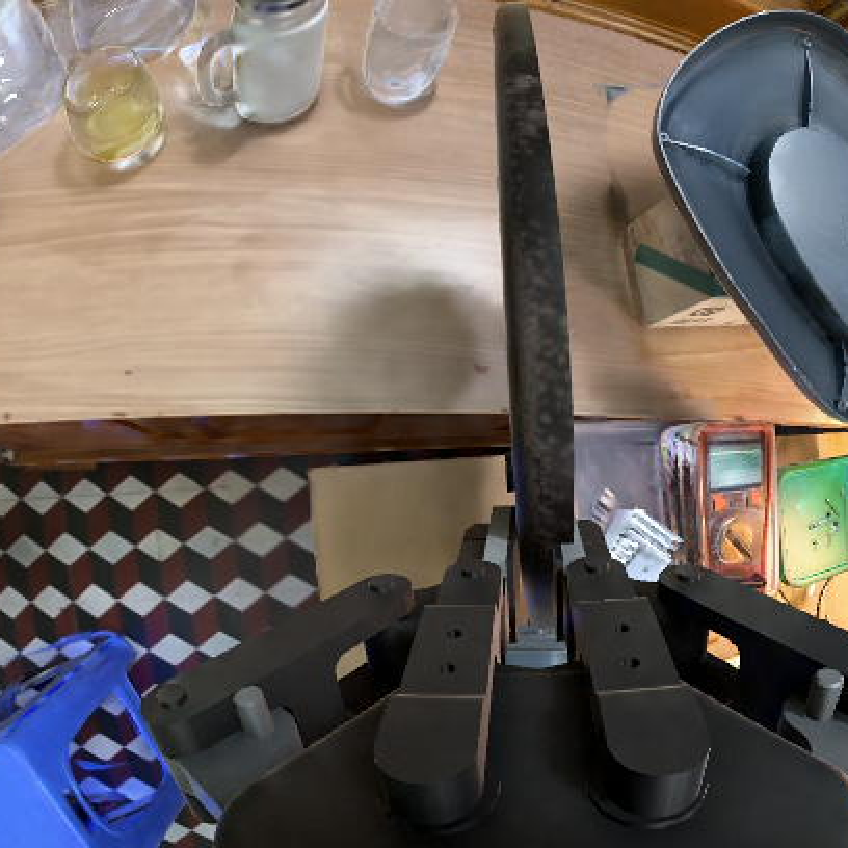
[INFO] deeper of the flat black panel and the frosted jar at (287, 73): The frosted jar.
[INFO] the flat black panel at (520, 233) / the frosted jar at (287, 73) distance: 35 cm.
